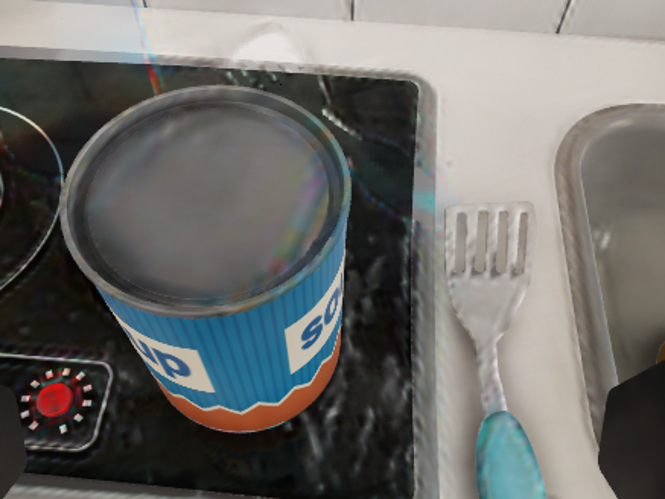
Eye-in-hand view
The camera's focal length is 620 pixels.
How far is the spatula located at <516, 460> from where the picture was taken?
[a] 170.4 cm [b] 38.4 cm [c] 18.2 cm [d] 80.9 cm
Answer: c
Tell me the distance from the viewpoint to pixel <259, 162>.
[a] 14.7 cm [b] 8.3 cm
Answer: a
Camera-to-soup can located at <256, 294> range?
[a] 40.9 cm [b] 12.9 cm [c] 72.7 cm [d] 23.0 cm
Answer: b
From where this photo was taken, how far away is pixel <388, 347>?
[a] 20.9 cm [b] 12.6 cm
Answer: a
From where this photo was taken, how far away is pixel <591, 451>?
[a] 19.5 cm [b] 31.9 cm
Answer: a
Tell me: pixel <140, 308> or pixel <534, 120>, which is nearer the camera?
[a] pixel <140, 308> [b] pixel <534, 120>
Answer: a
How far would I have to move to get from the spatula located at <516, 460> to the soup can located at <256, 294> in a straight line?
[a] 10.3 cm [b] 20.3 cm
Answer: a
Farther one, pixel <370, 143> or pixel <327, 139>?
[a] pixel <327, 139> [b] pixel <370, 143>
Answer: b
